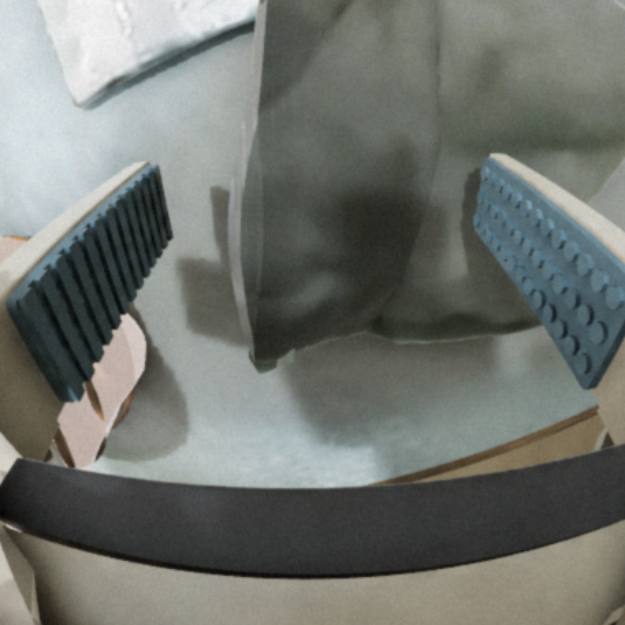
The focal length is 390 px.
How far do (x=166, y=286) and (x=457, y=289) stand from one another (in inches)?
4.24

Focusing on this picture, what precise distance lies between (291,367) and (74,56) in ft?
0.49

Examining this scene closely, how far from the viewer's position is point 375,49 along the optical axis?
0.07 m

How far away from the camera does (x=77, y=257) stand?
0.163ft

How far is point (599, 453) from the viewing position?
19 mm

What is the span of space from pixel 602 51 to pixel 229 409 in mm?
204

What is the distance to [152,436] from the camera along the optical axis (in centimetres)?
19.1

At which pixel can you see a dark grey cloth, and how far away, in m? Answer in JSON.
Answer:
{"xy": [311, 215], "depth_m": 0.080}

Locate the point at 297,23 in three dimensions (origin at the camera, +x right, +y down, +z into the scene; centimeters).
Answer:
(-0.3, -5.5, 6.0)

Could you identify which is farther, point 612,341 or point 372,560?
point 612,341

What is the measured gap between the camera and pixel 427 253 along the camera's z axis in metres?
0.11

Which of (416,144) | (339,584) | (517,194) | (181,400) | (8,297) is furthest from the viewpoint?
(181,400)

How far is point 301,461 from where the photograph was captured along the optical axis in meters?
0.20

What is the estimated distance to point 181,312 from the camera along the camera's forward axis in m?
0.15

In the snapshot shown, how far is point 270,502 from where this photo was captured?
0.062ft

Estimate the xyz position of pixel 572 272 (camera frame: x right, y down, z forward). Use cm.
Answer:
(4.0, -0.6, 5.1)

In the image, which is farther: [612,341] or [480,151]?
[480,151]

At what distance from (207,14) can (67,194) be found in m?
0.08
